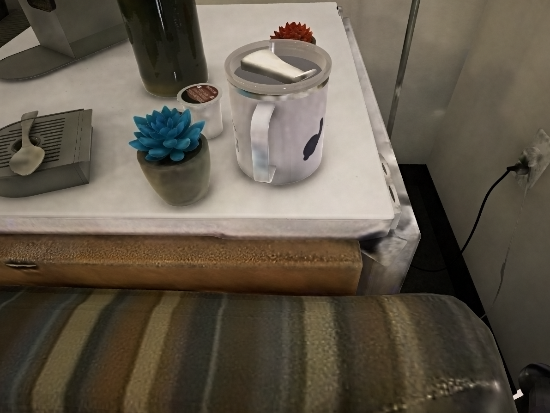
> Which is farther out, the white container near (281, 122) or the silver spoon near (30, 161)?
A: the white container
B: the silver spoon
B: the silver spoon
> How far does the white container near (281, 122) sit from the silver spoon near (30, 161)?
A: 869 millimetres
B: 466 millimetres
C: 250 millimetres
C: 250 millimetres
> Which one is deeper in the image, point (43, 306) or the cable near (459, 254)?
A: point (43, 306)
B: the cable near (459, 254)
B: the cable near (459, 254)
